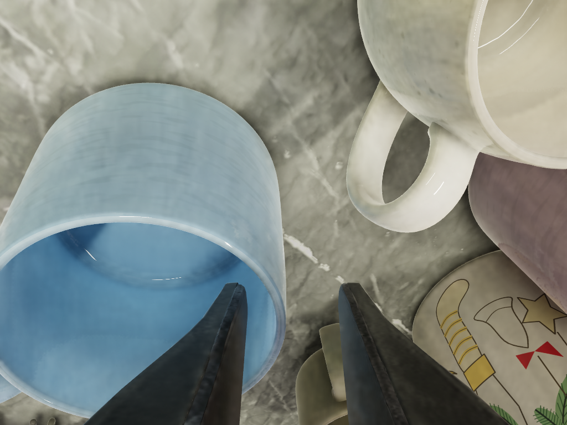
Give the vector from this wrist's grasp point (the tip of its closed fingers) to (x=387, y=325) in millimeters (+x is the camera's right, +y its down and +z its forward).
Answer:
(24, -6, -32)

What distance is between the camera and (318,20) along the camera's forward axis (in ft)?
0.597

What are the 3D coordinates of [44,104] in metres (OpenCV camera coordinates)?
(-0.094, -0.043, 0.187)

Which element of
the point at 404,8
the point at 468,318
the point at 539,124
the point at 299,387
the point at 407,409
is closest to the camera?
the point at 407,409

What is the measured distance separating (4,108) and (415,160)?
176 mm

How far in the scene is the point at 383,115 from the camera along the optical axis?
0.589 ft

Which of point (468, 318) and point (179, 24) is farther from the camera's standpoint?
point (468, 318)

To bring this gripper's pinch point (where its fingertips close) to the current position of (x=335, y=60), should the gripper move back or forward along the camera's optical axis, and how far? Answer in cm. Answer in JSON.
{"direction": "forward", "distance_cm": 3.7}

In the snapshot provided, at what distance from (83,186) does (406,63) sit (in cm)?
9.3

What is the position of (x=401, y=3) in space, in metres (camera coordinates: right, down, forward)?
(0.030, -0.053, 0.121)

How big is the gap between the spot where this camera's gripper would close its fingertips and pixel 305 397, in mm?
124

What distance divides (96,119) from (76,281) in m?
0.080

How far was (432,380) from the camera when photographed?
10.0 cm

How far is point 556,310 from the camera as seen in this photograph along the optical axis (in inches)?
8.53

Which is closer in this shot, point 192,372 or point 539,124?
point 192,372

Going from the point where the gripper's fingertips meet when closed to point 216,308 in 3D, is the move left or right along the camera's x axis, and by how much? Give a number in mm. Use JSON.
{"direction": "left", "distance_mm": 21}

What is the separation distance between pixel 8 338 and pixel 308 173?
0.439 feet

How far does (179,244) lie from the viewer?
222mm

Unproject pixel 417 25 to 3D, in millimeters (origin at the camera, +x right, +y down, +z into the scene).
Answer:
(33, -46, 117)

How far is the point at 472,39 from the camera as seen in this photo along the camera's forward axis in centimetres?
10.4

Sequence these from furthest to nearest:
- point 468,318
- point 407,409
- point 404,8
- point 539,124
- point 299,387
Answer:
point 299,387 > point 468,318 > point 539,124 > point 404,8 > point 407,409

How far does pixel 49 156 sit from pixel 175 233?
0.251 feet

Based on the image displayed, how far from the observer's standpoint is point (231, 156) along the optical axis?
16.0 cm

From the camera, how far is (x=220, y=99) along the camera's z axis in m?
0.194

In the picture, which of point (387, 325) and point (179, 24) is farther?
point (179, 24)

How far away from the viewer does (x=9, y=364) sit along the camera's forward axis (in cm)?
14.6

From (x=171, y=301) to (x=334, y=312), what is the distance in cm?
9.8
